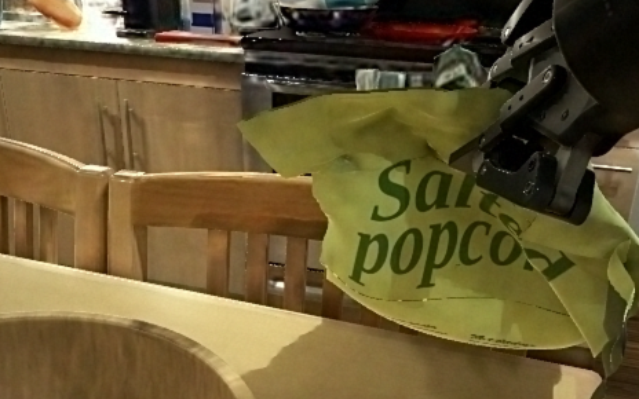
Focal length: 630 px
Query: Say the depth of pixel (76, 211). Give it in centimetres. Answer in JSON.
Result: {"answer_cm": 71.8}
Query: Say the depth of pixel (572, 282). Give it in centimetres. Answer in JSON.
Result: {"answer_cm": 38.9}
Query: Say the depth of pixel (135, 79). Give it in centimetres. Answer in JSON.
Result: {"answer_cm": 183.4}
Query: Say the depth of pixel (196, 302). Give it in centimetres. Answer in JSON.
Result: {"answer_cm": 65.4}
